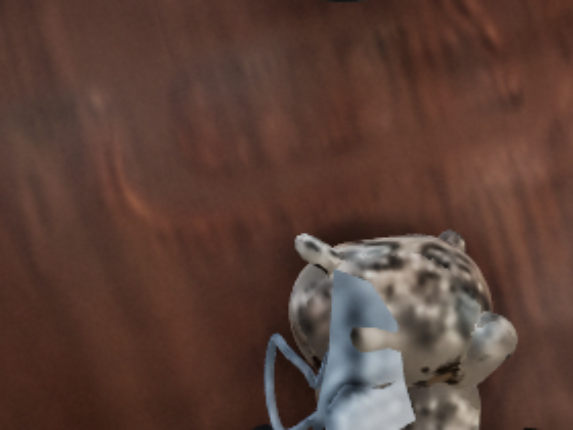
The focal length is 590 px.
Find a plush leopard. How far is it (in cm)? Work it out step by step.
Location: (395, 295)
Edge pixels: (293, 334), (480, 382)
Size in the image = sqrt((480 - 293)**2 + (382 - 334)**2) = 193 px
Physical size ~ 4.3 cm
Distance = focal length * physical size / size in the image = 590 * 4.3 / 193 = 13.1 cm
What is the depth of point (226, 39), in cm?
15.2
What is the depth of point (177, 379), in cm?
15.4
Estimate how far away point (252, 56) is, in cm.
15.2
